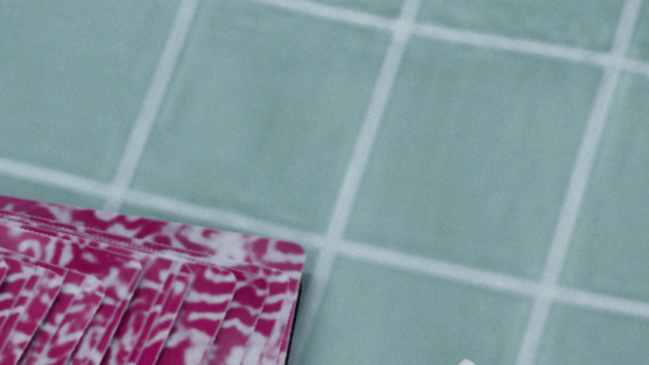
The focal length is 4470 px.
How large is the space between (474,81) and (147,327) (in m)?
0.078

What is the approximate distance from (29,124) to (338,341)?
0.229 feet

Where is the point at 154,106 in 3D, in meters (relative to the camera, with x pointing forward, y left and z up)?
(0.777, 0.030, 0.013)

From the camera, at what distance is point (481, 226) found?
2.493 ft

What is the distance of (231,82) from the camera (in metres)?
0.780

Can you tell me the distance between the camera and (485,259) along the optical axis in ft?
2.482

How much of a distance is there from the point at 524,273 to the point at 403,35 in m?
0.055

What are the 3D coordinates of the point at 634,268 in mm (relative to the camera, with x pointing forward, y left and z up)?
(753, -52, -15)

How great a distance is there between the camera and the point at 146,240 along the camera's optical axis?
0.754 metres

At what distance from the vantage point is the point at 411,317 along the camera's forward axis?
751mm

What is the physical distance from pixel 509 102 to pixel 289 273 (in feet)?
0.176

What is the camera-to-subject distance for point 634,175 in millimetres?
763

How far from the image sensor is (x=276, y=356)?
739 mm

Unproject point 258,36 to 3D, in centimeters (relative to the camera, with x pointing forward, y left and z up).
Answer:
(78.6, 1.2, 2.6)

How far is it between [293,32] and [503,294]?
6.7 centimetres

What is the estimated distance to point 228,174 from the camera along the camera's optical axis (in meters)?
0.768

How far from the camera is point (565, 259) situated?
0.755 meters

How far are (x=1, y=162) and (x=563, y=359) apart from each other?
0.104 m
